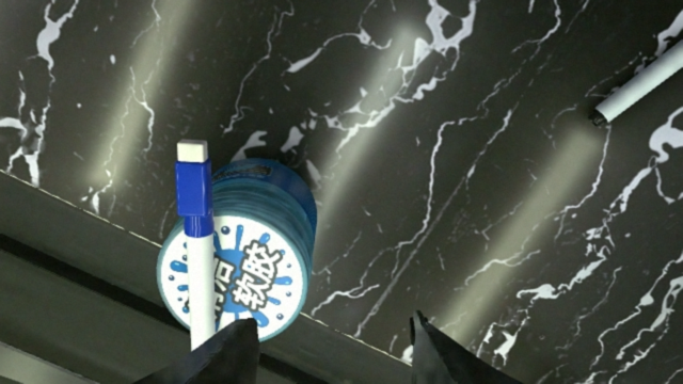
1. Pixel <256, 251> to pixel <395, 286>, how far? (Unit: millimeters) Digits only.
112
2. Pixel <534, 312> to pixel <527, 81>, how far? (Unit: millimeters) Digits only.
131
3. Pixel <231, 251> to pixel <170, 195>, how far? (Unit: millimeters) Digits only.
87
